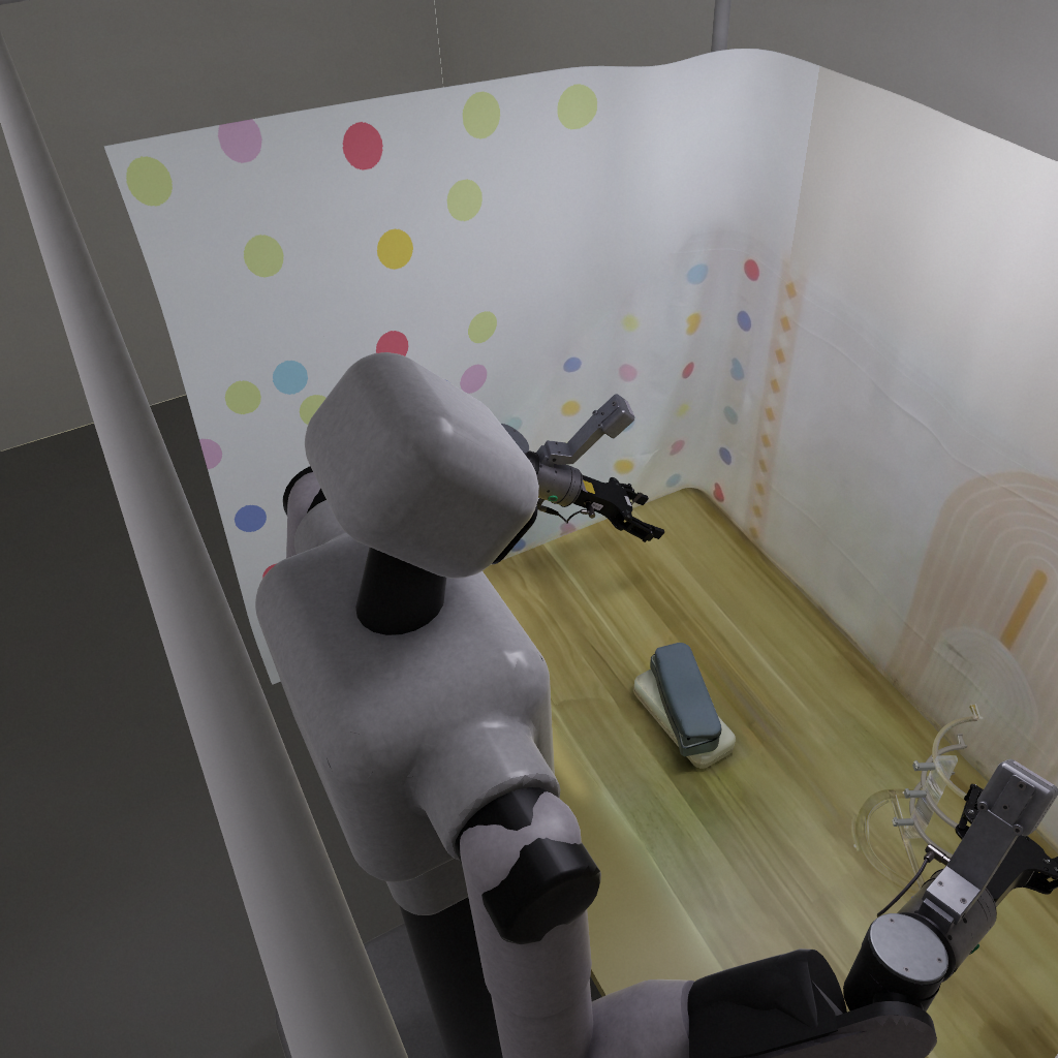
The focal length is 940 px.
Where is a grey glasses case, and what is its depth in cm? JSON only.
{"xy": [681, 664], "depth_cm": 130.6}
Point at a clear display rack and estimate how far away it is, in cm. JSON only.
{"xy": [927, 802], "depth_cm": 112.0}
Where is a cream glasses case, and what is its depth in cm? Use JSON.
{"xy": [653, 702], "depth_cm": 131.9}
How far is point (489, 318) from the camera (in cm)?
127.0
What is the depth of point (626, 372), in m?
1.43
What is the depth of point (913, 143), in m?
0.95
